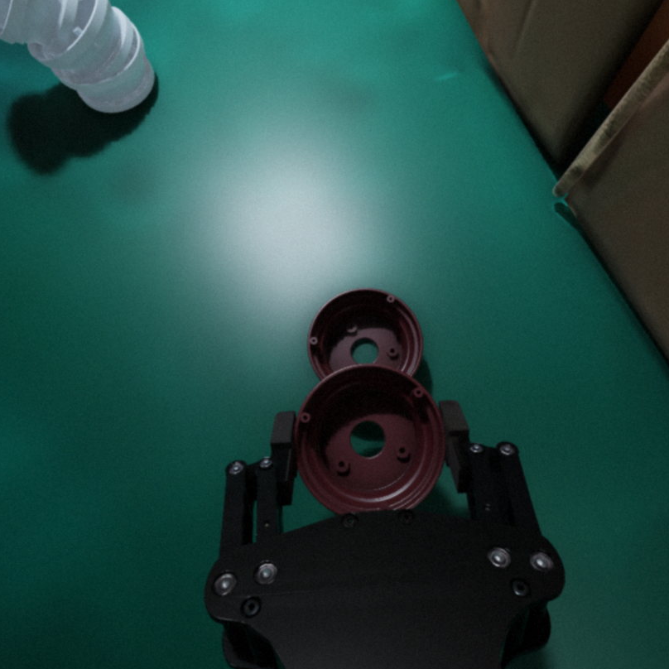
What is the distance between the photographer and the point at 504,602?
9.7 centimetres

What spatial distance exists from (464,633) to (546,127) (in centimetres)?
26.7

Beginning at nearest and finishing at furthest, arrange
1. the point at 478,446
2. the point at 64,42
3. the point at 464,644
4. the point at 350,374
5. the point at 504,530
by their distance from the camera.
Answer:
the point at 464,644 < the point at 504,530 < the point at 478,446 < the point at 350,374 < the point at 64,42

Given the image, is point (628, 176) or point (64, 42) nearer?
point (628, 176)

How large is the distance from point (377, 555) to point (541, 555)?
0.04 m

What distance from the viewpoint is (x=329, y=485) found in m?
0.17

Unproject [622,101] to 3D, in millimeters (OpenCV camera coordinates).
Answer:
(128, -103, 176)

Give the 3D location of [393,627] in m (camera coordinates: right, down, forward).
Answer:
(0.014, 0.066, 0.096)

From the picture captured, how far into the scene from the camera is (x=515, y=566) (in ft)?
0.34

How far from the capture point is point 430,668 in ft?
0.29

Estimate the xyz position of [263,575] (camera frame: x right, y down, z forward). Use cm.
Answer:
(-1.8, 6.1, 10.9)

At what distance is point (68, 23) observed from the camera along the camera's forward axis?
233mm

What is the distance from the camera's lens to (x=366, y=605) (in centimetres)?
10.0

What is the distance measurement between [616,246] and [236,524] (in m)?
0.24

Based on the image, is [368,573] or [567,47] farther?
[567,47]

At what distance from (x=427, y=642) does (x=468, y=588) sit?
0.02 m

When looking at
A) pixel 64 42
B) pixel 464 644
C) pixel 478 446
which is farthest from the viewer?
pixel 64 42

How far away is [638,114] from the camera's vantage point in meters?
0.18

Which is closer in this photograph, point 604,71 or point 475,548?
point 475,548

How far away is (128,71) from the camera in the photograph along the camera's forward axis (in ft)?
0.88

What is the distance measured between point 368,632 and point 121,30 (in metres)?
0.33

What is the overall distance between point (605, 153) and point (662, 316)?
92 millimetres

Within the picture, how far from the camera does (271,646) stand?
0.10 meters
